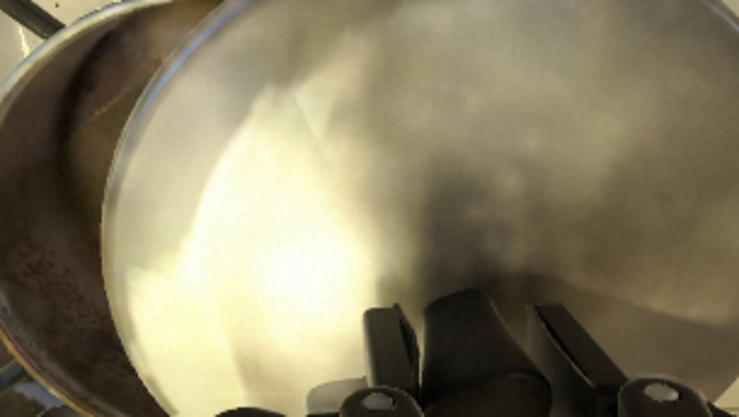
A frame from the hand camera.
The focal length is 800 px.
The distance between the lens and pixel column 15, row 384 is 25 centimeters.
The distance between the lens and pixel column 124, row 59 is 25 centimeters.
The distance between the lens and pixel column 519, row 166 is 16 centimeters.
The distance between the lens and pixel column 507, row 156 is 16 centimeters.
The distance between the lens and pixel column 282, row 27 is 15 centimeters.
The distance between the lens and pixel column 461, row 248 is 17 centimeters.
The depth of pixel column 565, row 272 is 17 centimeters.
